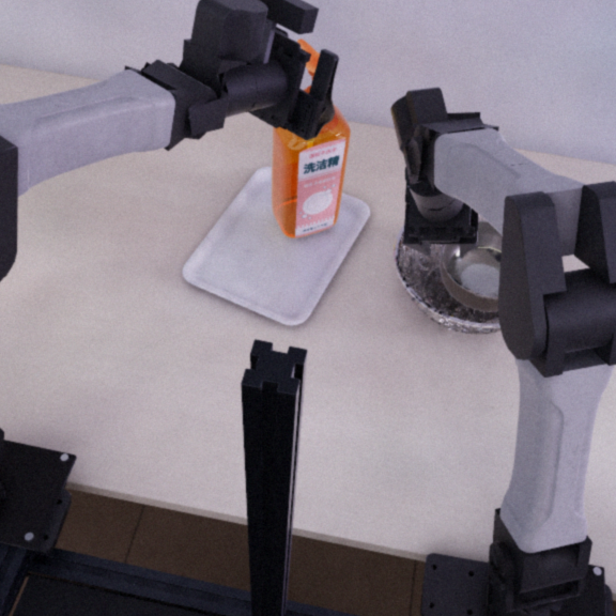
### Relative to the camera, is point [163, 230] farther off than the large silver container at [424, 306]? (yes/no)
Yes

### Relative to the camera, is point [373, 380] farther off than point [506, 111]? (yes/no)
No

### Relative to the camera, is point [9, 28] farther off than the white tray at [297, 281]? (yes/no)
Yes

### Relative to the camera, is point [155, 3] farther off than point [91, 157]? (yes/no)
Yes

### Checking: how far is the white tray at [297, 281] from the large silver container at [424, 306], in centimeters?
19.8 cm

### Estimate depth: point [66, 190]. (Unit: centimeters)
113.1 cm

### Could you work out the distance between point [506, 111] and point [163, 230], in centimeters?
56.7 cm

